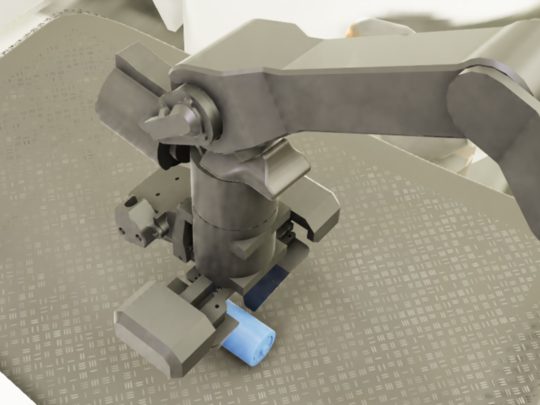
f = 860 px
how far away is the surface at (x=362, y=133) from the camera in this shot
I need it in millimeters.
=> 410
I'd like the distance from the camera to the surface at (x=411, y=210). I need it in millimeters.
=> 800
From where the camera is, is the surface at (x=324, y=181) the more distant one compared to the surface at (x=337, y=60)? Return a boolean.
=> True
